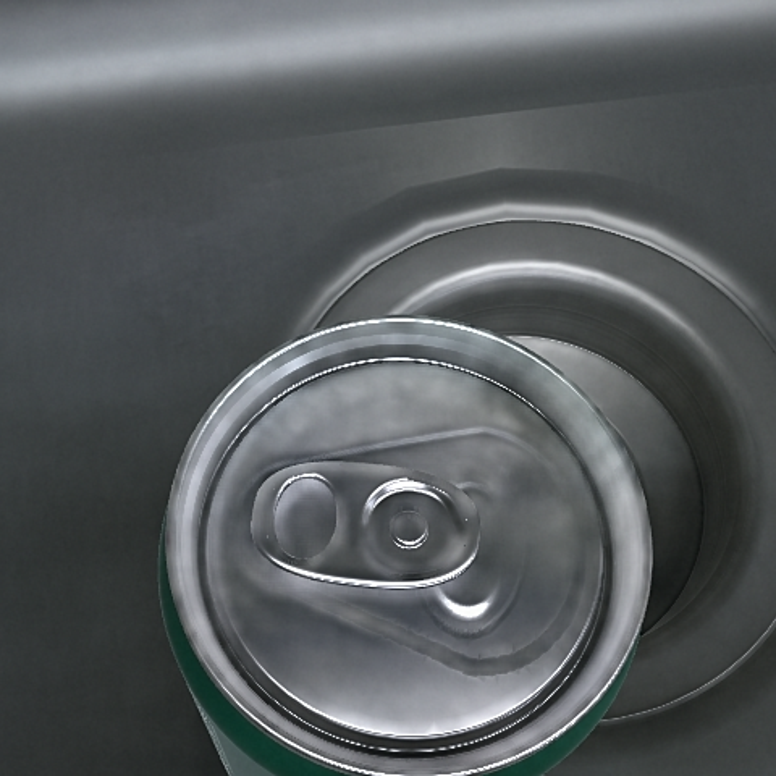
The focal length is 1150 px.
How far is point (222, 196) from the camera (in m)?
0.264
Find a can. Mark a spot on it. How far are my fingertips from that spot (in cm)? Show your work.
Where the fingertips would meet: pixel (394, 624), depth ≈ 10.7 cm
Can: pixel (417, 527), depth ≈ 12.6 cm
Forward = object depth - fingertip depth = 12.6 - 10.7 = 1.9 cm
Right of the fingertips ≈ 0.4 cm
Down from the fingertips ≈ -0.7 cm
Distance = √(forward² + right² + down²) = √(1.9² + 0.4² + (-0.7)²) = 2.1 cm
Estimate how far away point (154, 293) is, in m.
0.256
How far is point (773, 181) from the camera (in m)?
0.266
